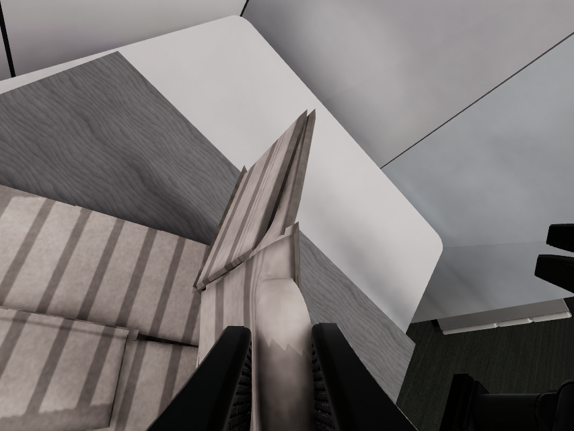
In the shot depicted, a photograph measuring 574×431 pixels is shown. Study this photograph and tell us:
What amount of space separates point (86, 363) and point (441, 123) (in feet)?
1.912

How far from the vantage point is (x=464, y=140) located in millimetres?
568

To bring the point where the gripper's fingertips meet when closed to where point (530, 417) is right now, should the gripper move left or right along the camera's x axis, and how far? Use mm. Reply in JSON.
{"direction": "right", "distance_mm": 293}

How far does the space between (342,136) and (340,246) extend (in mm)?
231

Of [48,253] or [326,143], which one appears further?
[326,143]

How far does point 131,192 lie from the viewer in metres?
0.304

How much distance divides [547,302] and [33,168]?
150.5cm

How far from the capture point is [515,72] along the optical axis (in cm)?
47.7

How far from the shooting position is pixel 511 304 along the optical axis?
2.323ft

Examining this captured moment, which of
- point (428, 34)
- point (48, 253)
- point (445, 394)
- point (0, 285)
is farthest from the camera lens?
point (445, 394)

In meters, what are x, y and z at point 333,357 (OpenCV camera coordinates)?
(0.008, 0.026, 0.061)

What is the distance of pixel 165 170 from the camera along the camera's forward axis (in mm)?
329

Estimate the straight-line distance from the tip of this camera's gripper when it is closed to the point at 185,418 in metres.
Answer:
0.035

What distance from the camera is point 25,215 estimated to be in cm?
25.0

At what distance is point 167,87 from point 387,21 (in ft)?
1.147

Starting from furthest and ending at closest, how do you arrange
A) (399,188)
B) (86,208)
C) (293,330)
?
1. (399,188)
2. (86,208)
3. (293,330)

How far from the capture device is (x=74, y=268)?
252mm

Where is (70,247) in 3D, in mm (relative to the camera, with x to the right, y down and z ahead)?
(-163, 24, 256)

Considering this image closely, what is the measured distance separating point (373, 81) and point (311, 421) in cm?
61.0

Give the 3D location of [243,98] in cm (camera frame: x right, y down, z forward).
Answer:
(-7.2, -19.3, 56.1)

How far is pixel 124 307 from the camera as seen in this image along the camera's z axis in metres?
0.257

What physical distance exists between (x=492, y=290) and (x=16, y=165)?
81.0 centimetres

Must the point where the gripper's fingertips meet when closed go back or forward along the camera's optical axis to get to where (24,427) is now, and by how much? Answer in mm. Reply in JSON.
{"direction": "forward", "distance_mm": 120}

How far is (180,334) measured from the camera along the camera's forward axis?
10.60 inches

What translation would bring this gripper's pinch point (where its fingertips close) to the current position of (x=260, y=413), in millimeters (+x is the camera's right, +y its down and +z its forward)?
(-4, 6, -11)

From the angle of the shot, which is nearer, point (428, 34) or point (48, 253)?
point (48, 253)
